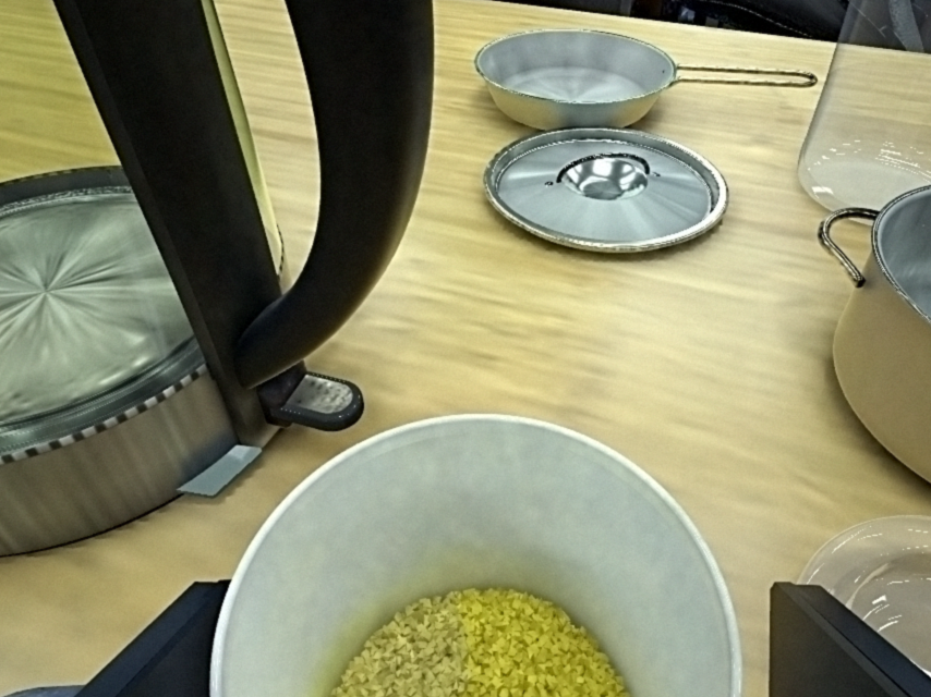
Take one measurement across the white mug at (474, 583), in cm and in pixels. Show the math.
Actual size ≈ 7.3 cm
Endpoints: (230, 583), (724, 583)
Size in the image = 724 - 230 = 494 px
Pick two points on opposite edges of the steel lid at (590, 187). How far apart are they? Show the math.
Actual size ≈ 12.0 cm
Endpoints: (483, 181), (729, 197)
Size in the image = sqrt((729 - 483)^2 + (197 - 181)^2) = 247 px
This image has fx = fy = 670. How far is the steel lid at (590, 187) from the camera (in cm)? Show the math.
Depth = focal length * actual size / size in the image = 670 * 12.0 / 247 = 32.6 cm
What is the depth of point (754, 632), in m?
0.18
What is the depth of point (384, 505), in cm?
12.7
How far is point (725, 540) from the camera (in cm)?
19.6
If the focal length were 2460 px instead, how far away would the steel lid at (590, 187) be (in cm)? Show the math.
Depth = focal length * actual size / size in the image = 2460 * 12.0 / 247 = 119.5 cm
